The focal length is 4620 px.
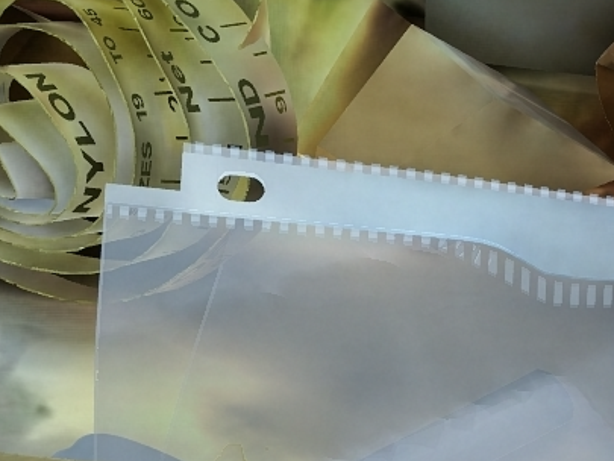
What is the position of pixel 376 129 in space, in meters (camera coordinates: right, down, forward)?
(0.011, -0.016, 0.720)

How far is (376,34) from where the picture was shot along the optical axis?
28.90 inches

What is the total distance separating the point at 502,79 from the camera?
0.734 metres

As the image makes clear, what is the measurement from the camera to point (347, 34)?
2.384 ft

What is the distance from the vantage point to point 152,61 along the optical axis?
2.309 feet

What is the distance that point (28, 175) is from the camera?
27.86 inches

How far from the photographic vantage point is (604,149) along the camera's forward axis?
28.86 inches

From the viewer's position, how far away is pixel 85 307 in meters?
0.715

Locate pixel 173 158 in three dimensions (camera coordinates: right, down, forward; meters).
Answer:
(-0.020, -0.011, 0.702)

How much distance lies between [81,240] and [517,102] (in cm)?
7.3

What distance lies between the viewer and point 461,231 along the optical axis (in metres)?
0.676

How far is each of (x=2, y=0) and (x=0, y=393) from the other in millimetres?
63
